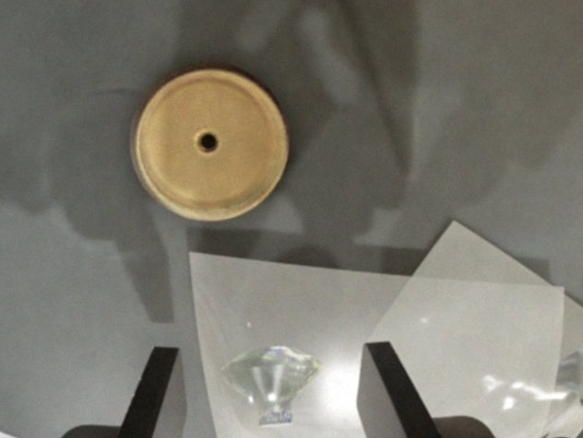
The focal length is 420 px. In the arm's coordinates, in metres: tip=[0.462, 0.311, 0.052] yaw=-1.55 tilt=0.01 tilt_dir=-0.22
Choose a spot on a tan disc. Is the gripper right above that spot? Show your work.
Tan disc: at (209, 175)
Where the gripper would land: (270, 357)
Offset right in the picture: about -0.016 m
Offset up in the picture: about 0.050 m
Picture right, in the arm's axes = (cos(yaw), sin(yaw)) = (cos(-1.55), sin(-1.55)) = (0.021, -1.000)
Picture up, in the arm's axes = (-sin(yaw), cos(yaw)) = (1.000, 0.021)
Move = offset right * picture right + offset up * picture up = -0.016 * (0.021, -1.000) + 0.050 * (1.000, 0.021) = (0.050, 0.017) m
Goal = tip + move = (0.462, 0.311) + (0.050, 0.017) = (0.512, 0.328) m
Length of the move = sqrt(0.050^2 + 0.017^2) = 0.053 m
Lined up (within 0.02 m)? 0.053 >= 0.02, so no
